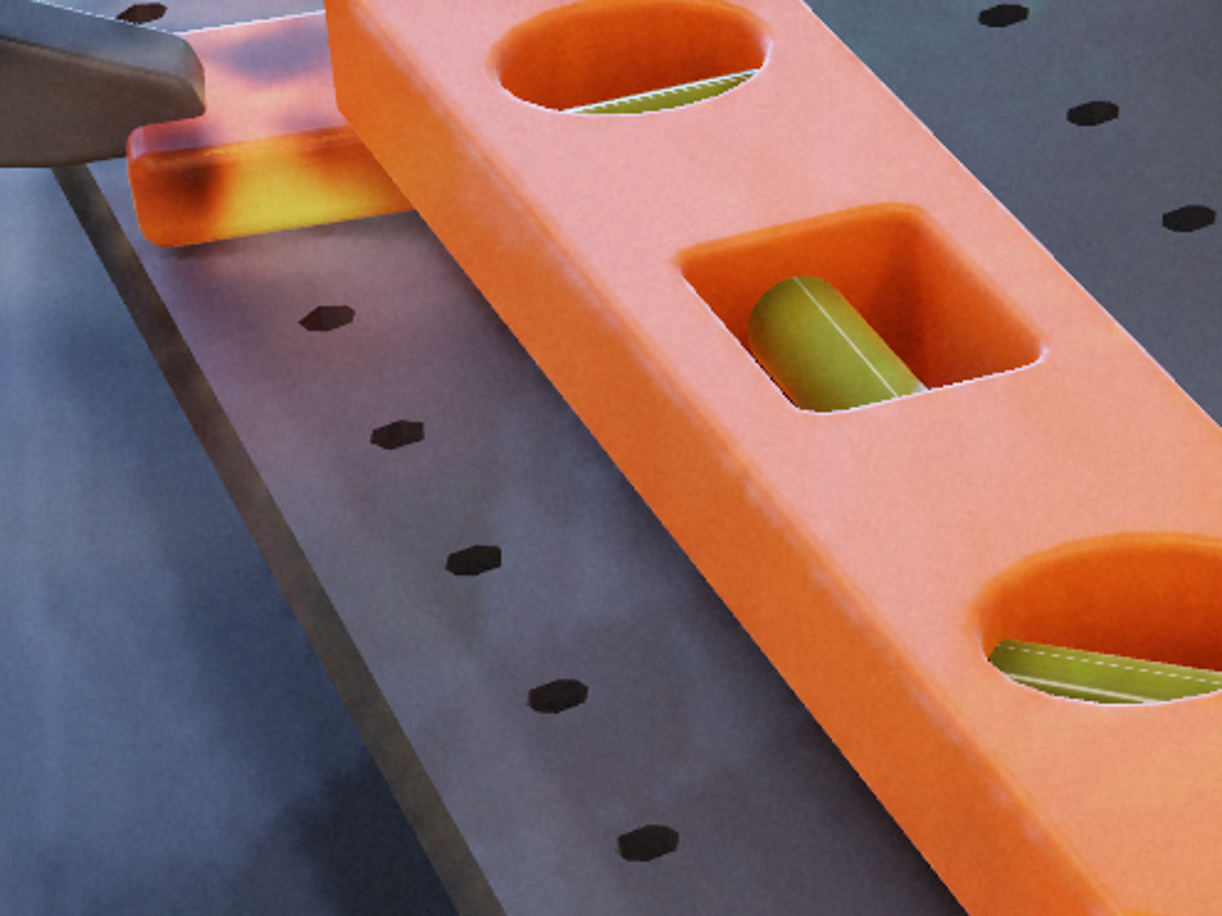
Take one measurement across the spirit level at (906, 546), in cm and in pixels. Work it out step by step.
Actual size ≈ 3.9 cm
Edge pixels: (767, 656), (1150, 355)
Apparent size = √((1150 − 767)² + (656 − 355)²) = 487 px
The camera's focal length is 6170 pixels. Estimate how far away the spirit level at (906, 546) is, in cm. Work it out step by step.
Distance from the camera = focal length × actual size / apparent size = 6170 × 3.9 / 487 = 49.4 cm
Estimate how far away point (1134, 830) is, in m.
0.433
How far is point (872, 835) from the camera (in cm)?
48.7
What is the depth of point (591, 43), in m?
0.560
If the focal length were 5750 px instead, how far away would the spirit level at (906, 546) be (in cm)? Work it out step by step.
Distance from the camera = focal length × actual size / apparent size = 5750 × 3.9 / 487 = 46.0 cm
